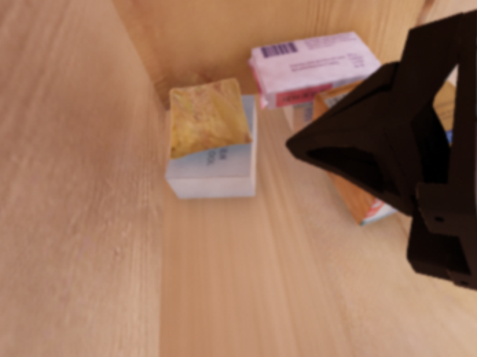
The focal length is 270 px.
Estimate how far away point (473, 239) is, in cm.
7.5
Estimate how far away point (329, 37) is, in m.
0.264
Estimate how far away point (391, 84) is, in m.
0.111
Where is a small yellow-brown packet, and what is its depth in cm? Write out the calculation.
Position in the image: (201, 105)
Edge pixels: (172, 124), (243, 109)
Apparent size = √((243 - 172)² + (124 - 109)²) = 73 px
Physical size ≈ 5.7 cm
Distance from the camera = focal length × physical size / apparent size = 270 × 5.7 / 73 = 21.1 cm
